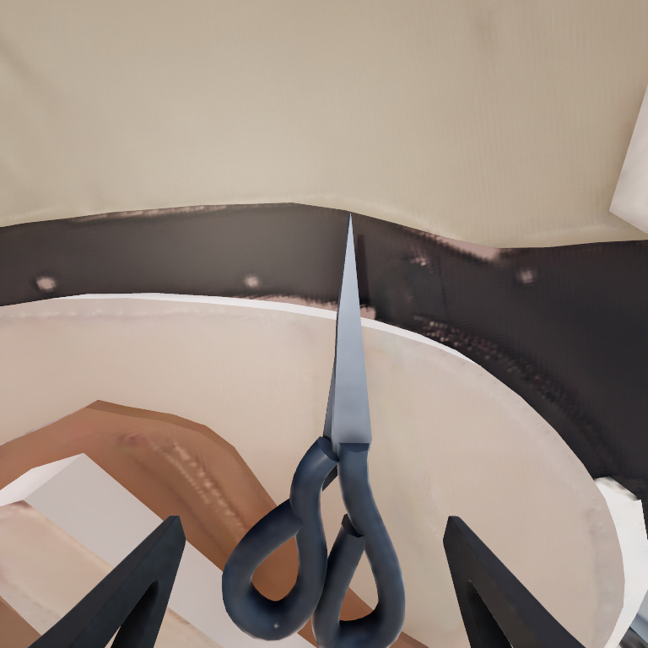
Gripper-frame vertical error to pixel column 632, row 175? Moving 0.118 m up aligns it.
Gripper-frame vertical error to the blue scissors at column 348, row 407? Moving 0.016 m up aligns it.
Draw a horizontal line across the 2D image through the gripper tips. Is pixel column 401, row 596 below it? Yes.
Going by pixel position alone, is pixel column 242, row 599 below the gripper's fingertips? Yes.
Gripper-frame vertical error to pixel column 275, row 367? Moving 0.030 m up aligns it.
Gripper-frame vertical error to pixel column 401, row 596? Moving 0.081 m down aligns it.
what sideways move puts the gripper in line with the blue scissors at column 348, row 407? 0.014 m right.
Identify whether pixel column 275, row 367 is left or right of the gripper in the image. That's left.
